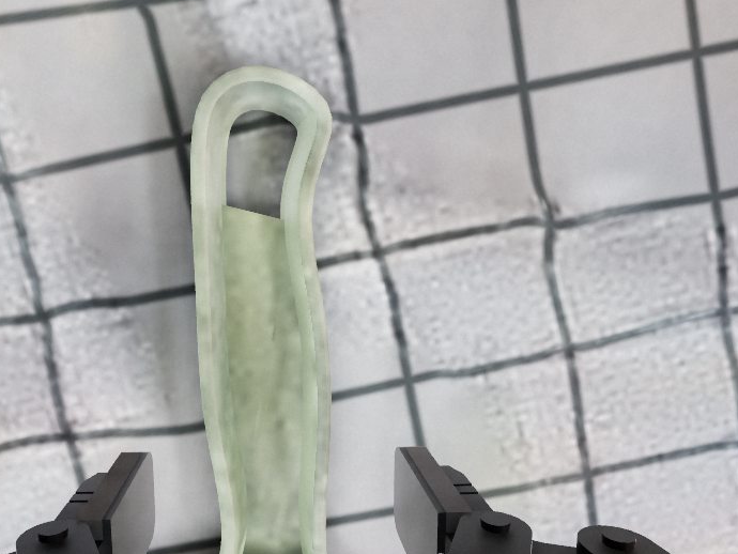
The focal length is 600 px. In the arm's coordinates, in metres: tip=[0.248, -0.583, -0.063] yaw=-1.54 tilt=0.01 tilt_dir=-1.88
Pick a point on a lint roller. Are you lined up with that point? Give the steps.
Lint roller: at (286, 364)
Going straight down, the gripper lands at: (273, 455)
Error right in the image ≈ 0.005 m
Error up in the image ≈ 0.027 m
Image right, in the arm's axes = (cos(yaw), sin(yaw)) = (cos(-1.54), sin(-1.54)) = (0.031, -1.000)
Image up, in the arm's axes = (-sin(yaw), cos(yaw)) = (1.000, 0.031)
Move = error right * image right + error up * image up = 0.005 * (0.031, -1.000) + 0.027 * (1.000, 0.031) = (0.027, -0.004) m
Target = tip + move = (0.248, -0.583) + (0.027, -0.004) = (0.275, -0.587) m
Distance to move = sqrt(0.027^2 + (-0.004)^2) = 0.027 m
Lined up (within 0.02 m)? 0.027 >= 0.02, so no
